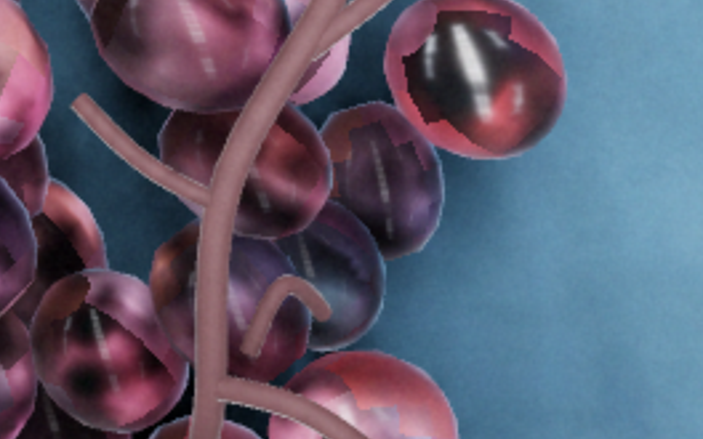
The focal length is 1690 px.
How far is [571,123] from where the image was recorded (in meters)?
0.207

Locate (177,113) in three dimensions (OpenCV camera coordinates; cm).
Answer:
(-1.8, -1.1, 17.3)

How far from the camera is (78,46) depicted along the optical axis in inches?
7.88

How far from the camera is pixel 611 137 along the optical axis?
0.681 feet

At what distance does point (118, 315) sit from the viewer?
0.584 ft

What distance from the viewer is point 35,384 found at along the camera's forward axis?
19.0cm

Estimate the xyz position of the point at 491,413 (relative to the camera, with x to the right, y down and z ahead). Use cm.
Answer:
(1.7, 2.4, 21.6)

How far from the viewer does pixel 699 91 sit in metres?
0.207

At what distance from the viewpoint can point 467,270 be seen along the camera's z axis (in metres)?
0.211

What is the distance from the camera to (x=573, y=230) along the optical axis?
0.690 feet

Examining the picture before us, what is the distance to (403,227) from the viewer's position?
19.4cm

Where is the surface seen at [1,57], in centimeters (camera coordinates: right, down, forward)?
(-3.3, -1.5, 15.8)
